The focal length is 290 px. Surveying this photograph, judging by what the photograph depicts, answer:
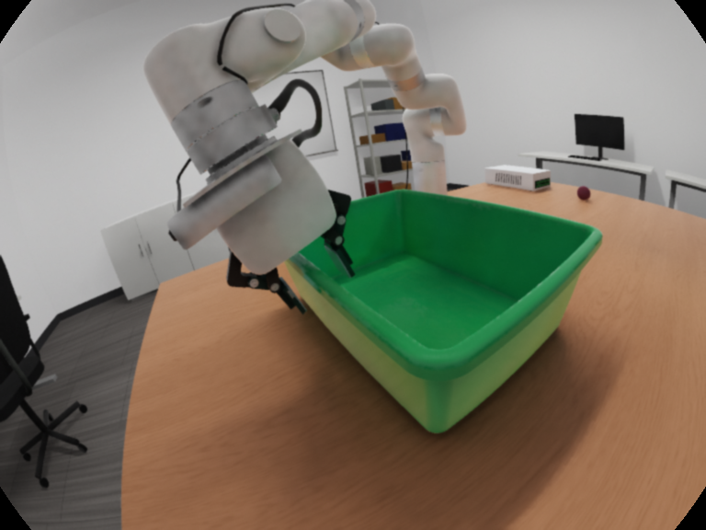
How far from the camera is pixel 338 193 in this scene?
29.2 centimetres

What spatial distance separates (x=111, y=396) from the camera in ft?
3.935

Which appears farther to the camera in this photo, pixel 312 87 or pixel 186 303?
pixel 186 303

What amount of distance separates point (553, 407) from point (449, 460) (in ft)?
0.387

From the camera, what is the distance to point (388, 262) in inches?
21.84

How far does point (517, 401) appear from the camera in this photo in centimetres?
22.9

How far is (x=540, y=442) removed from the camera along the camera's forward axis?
0.181 meters

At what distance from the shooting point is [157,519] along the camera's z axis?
14.3 centimetres

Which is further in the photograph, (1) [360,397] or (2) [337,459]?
(1) [360,397]

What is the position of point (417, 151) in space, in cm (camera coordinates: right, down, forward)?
(17.5, -30.6, 72.1)

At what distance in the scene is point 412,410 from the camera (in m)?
0.232

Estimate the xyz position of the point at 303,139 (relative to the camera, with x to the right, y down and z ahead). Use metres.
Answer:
(-0.047, -0.120, 0.254)

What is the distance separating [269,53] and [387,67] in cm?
42.7

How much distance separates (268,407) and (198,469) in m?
0.108

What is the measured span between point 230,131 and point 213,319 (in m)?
0.377

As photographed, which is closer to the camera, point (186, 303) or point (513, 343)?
point (513, 343)

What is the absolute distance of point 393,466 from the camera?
0.657 feet
